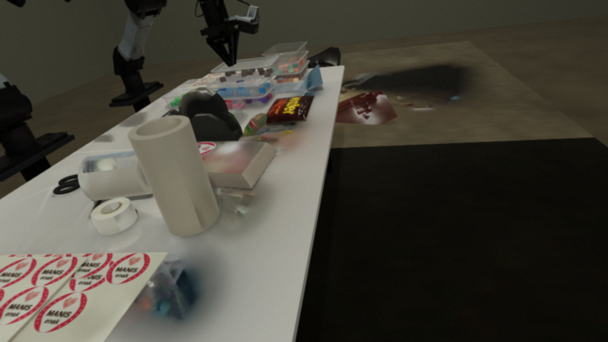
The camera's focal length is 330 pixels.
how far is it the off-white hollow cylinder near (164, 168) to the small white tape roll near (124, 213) 5.5 inches
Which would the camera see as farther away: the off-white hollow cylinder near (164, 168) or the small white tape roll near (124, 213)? The small white tape roll
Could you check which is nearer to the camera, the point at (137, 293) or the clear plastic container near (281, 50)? The point at (137, 293)
